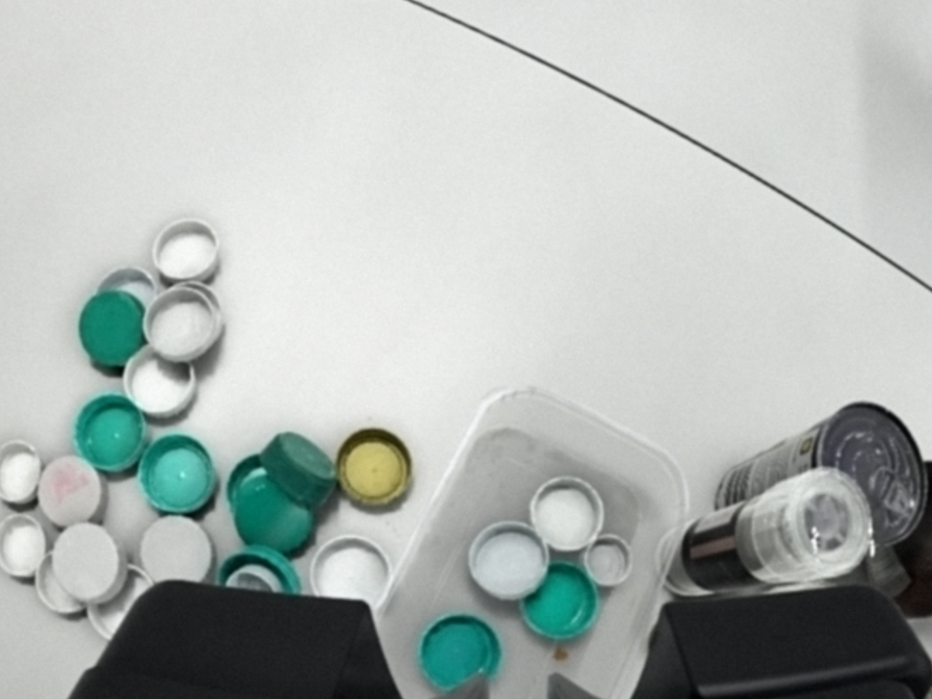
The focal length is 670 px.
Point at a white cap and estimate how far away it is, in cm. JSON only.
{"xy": [555, 519], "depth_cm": 35.4}
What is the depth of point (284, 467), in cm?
29.4
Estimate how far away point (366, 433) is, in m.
0.34
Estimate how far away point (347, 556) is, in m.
0.32
